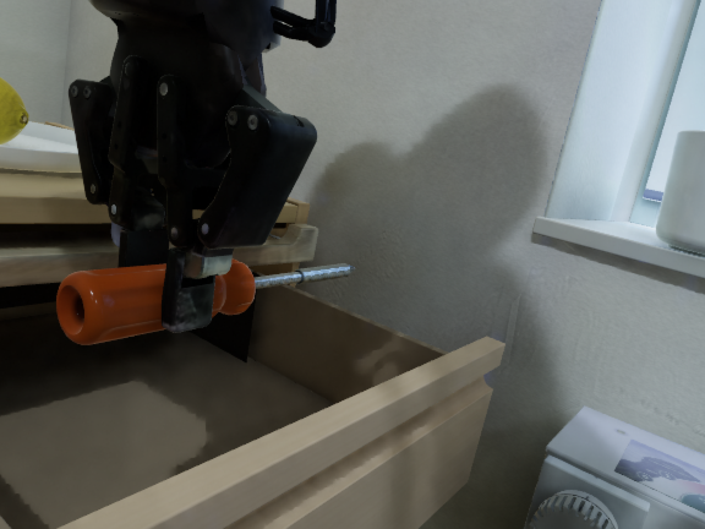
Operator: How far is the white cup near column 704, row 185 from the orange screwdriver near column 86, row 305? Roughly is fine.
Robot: Close to 0.45 m.
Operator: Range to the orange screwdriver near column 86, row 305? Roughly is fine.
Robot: About 0.22 m from the camera.
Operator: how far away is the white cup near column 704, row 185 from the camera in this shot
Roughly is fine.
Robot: Roughly 0.42 m.
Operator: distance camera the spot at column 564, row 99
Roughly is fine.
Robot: It's about 0.51 m away.
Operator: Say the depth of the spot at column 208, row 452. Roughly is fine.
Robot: It's 0.43 m away.
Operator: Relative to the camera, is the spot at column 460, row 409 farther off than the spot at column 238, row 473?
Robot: Yes.
